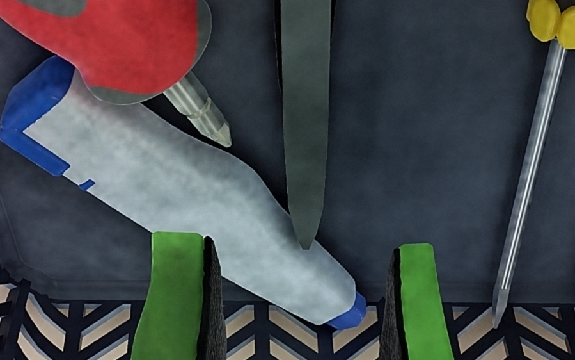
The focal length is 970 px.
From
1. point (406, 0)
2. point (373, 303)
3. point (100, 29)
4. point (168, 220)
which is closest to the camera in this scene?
point (100, 29)

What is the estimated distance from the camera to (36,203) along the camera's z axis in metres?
0.248

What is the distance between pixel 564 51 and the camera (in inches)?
7.64

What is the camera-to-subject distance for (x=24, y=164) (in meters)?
0.238

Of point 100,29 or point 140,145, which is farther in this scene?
point 140,145

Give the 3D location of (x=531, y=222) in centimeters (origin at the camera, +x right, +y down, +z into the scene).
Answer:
(6.4, 1.1, 25.0)

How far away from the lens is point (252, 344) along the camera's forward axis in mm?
295

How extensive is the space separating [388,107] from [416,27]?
0.023 m

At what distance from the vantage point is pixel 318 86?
0.641 ft

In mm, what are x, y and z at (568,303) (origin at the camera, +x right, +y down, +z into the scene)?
(79, 35, 268)

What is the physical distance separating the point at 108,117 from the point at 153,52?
3.4 cm

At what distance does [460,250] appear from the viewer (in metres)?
0.258

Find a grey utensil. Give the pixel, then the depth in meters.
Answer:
[307, 168], 0.213 meters

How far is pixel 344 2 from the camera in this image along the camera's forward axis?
0.663 feet

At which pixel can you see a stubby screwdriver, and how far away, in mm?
[62,6], 159 mm

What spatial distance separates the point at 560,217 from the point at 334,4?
3.72 inches

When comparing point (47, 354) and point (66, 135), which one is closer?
point (66, 135)

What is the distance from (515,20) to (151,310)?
11.2 centimetres

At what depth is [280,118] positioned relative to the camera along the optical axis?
0.226m
